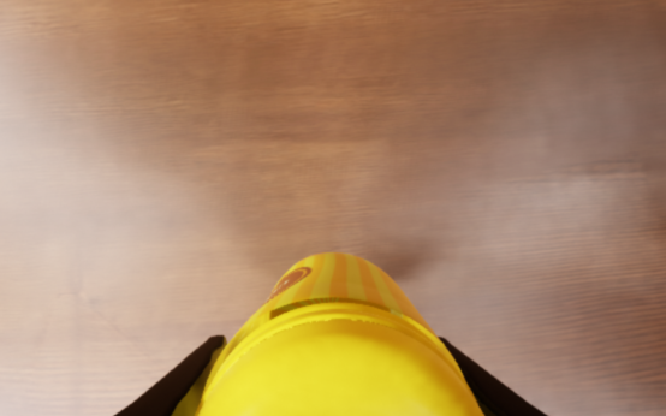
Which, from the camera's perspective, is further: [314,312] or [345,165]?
[345,165]

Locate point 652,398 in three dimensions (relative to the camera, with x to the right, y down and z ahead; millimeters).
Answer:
(164, 97, 194)

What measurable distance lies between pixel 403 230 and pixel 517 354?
87mm

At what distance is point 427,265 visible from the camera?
0.185 metres

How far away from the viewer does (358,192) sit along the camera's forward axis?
181 millimetres

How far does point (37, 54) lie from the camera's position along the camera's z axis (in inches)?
6.72

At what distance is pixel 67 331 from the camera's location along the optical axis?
7.20 inches

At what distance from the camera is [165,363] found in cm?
18.6

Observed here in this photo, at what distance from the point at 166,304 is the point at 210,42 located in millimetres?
135

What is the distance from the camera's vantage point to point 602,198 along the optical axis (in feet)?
0.606

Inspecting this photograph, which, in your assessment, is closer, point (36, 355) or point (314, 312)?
point (314, 312)

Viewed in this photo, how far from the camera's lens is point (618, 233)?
186 mm

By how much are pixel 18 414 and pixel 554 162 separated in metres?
0.303

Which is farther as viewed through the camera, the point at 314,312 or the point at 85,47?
the point at 85,47

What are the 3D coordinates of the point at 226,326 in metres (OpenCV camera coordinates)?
(-0.055, 0.060, 0.185)

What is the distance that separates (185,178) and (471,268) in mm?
153

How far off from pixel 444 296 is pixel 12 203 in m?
0.224

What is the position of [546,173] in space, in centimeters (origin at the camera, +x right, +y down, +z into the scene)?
(10.9, -1.8, 18.3)

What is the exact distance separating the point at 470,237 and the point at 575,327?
0.234ft

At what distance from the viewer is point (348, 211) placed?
0.182 metres

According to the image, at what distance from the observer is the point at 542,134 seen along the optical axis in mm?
181
